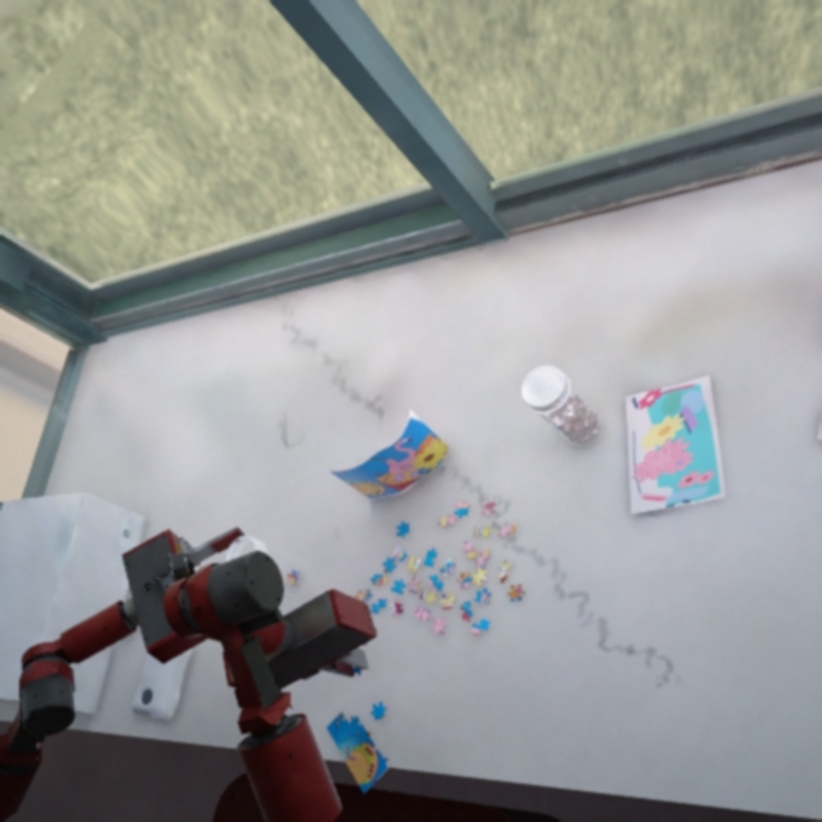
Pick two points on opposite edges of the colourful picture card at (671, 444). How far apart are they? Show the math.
Physical size ≈ 10.1 cm
Endpoints: (629, 450), (717, 438)
Apparent size = √((717 − 629)² + (450 − 438)²) = 89 px
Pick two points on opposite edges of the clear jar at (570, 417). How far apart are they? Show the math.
Physical size ≈ 4.9 cm
Endpoints: (558, 431), (587, 401)
Apparent size = √((587 − 558)² + (431 − 401)²) = 42 px
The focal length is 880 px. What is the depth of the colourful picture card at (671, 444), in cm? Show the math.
Depth = focal length × physical size ÷ apparent size = 880 × 10.1 ÷ 89 = 99.9 cm
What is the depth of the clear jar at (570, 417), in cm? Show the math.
Depth = focal length × physical size ÷ apparent size = 880 × 4.9 ÷ 42 = 102.7 cm
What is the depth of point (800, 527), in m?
0.918
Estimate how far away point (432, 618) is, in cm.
111.3
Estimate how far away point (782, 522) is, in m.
0.929
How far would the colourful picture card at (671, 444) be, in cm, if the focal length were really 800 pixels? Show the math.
Depth = focal length × physical size ÷ apparent size = 800 × 10.1 ÷ 89 = 90.8 cm
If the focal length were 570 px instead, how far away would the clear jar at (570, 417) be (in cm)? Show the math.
Depth = focal length × physical size ÷ apparent size = 570 × 4.9 ÷ 42 = 66.5 cm
